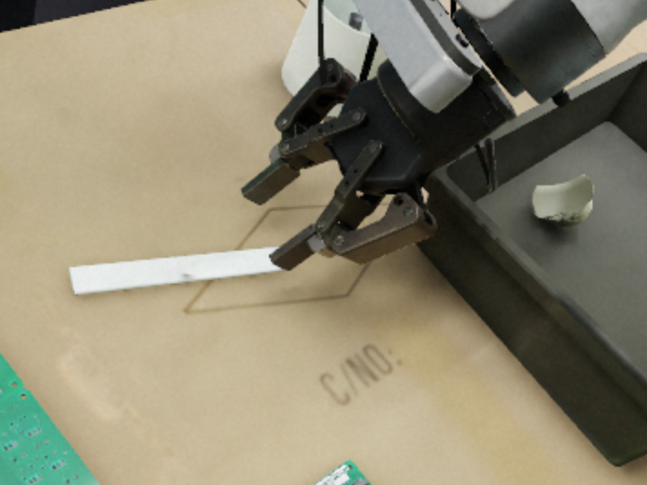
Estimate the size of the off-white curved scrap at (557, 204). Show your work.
Actual span ≈ 5.3 cm
Opposite edges: (532, 211), (592, 196)
Span in pixels = sqrt((592 - 532)^2 + (211 - 196)^2) = 62 px
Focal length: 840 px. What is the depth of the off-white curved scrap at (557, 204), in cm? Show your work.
Distance from the camera = focal length * actual span / span in pixels = 840 * 5.3 / 62 = 71.8 cm
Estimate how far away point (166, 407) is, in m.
0.499
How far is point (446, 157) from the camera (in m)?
0.505
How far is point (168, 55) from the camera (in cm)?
70.0
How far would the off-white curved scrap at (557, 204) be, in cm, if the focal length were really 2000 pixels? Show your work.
Distance from the camera = focal length * actual span / span in pixels = 2000 * 5.3 / 62 = 171.0 cm
